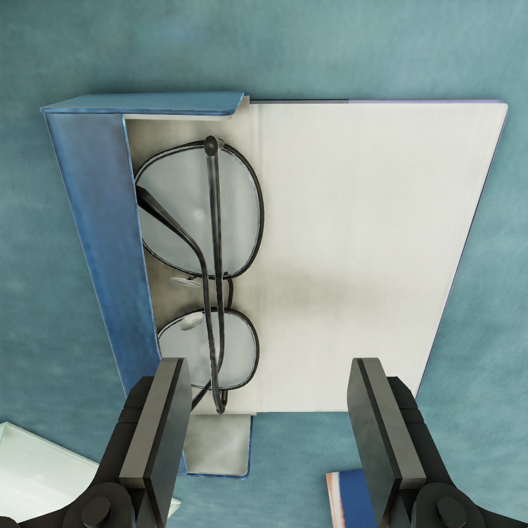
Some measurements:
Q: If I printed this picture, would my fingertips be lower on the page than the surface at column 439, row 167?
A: yes
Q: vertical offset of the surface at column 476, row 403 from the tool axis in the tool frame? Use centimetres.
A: down 8
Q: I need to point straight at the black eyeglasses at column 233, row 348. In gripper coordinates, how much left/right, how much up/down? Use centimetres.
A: left 2 and down 4
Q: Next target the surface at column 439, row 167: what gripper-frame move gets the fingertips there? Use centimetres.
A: right 6, up 5 and forward 5
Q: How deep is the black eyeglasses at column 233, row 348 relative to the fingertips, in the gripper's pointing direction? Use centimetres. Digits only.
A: 5
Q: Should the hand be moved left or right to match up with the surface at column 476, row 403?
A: right
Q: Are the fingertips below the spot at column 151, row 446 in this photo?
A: no
